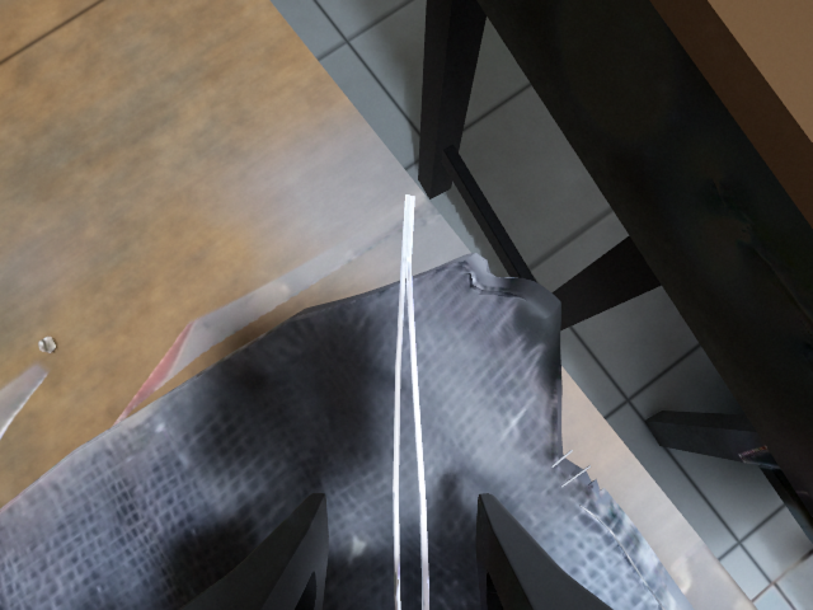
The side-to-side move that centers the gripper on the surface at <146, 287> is 9.5 cm left.
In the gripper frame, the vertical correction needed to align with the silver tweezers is 4.6 cm up.
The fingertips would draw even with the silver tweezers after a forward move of 5.4 cm.
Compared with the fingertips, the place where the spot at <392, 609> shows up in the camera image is lower.
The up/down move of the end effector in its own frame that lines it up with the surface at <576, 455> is 3.3 cm down.
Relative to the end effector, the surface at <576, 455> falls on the right.
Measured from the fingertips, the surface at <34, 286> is 16.7 cm away.
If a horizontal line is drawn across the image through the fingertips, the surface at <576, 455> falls above it.
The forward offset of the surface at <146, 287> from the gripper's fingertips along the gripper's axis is 9.5 cm.
